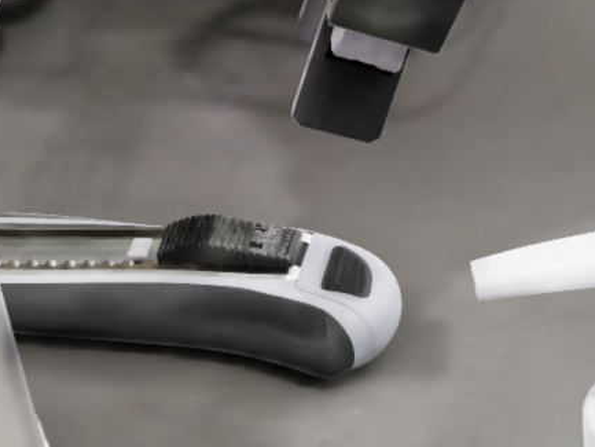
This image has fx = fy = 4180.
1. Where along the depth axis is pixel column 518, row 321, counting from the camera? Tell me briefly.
From the lens, pixel column 518, row 321 is about 105.0 centimetres away.
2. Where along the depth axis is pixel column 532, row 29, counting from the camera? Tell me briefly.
From the lens, pixel column 532, row 29 is about 115.3 centimetres away.
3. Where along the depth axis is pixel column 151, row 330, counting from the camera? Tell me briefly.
From the lens, pixel column 151, row 330 is about 104.6 centimetres away.
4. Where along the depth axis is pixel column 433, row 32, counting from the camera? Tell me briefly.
From the lens, pixel column 433, row 32 is about 93.4 centimetres away.
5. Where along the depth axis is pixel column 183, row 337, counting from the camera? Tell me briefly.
From the lens, pixel column 183, row 337 is about 104.5 centimetres away.
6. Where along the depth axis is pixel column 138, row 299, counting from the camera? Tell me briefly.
From the lens, pixel column 138, row 299 is about 104.5 centimetres away.
